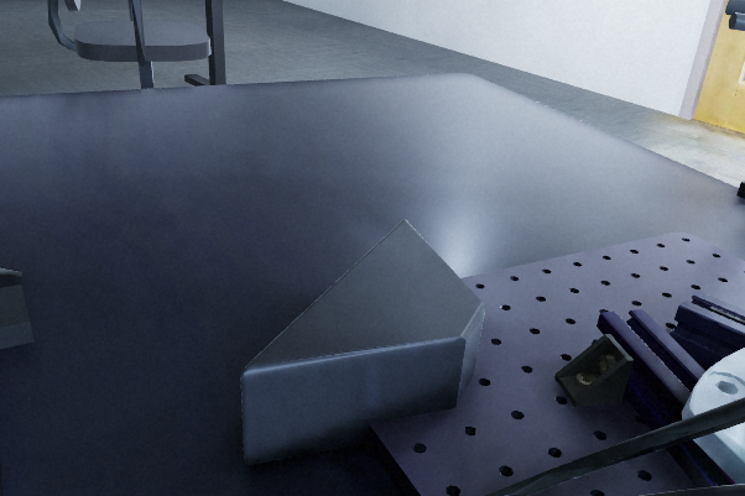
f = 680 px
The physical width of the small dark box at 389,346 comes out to 62 millimeters.
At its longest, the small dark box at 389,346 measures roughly 118 millimeters.
